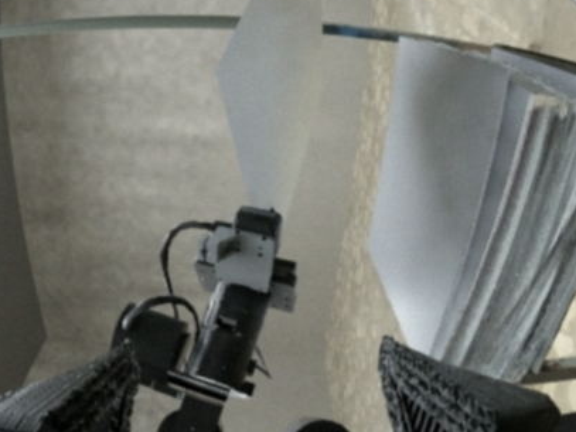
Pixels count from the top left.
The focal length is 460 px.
The three-part move needed to put the fingertips on the grey metal sheet at pixel [262, 70] is 1.0 centimeters to the right, 9.8 centimeters up and 23.4 centimeters forward.
The z-distance from the camera to the spot at [491, 334] is 47.8 centimeters.
For alignment with the spot at [532, 241], the direction of travel is right.
